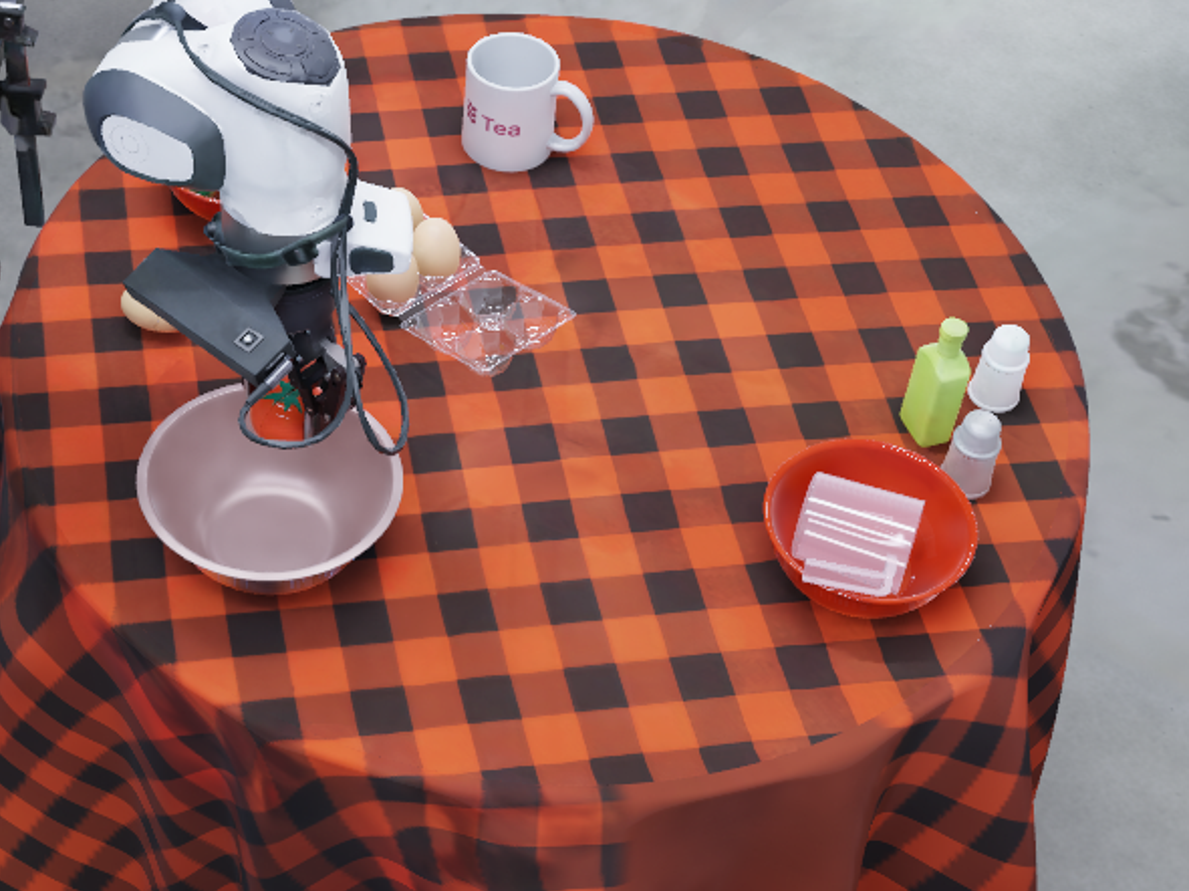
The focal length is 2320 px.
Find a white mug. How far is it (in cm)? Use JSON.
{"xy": [506, 136], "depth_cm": 207.6}
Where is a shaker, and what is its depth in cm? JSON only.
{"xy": [962, 468], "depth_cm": 184.6}
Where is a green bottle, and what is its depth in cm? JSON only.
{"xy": [940, 359], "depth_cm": 184.3}
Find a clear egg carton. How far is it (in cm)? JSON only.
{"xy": [494, 317], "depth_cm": 192.3}
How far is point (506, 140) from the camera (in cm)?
207.9
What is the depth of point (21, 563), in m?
1.844
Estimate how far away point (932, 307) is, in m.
2.014
